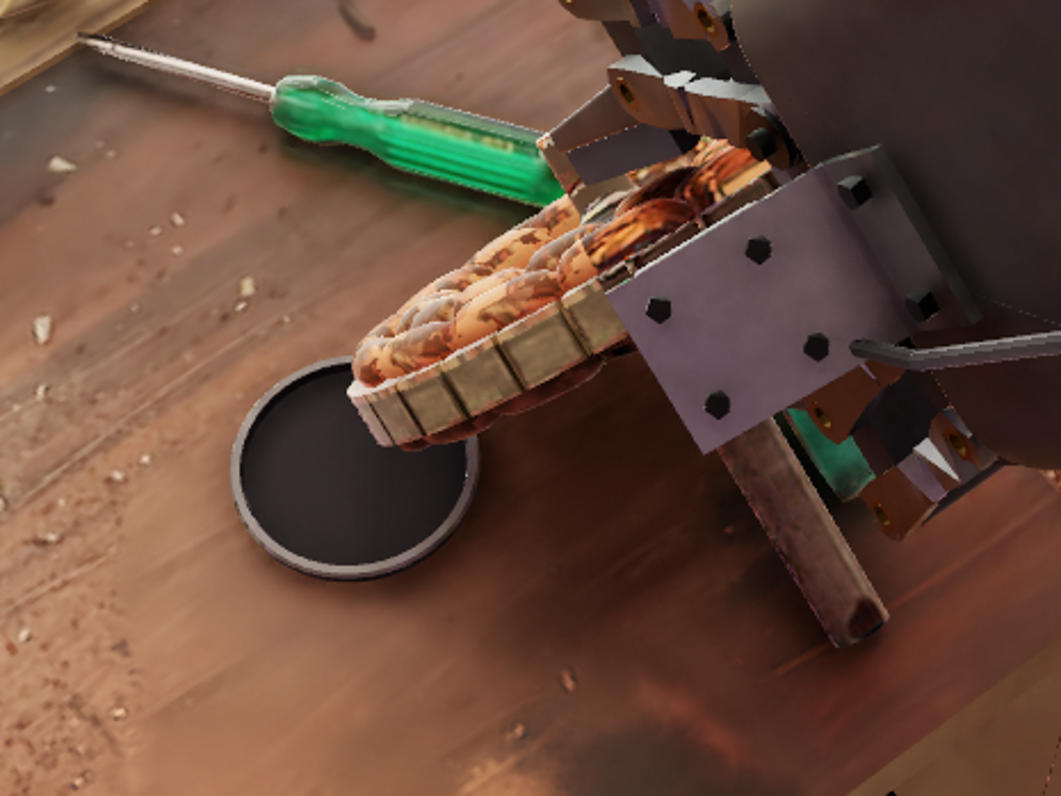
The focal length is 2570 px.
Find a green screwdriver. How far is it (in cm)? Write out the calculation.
Location: (331, 110)
Opposite edges: (313, 143), (330, 79)
Apparent span = √((330 − 313)² + (143 − 79)²) = 66 px
Actual span ≈ 1.5 cm
Distance = focal length × actual span ÷ apparent span = 2570 × 1.5 ÷ 66 = 58.4 cm
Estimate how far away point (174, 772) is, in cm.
54.7
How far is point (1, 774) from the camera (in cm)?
55.1
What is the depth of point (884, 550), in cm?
55.3
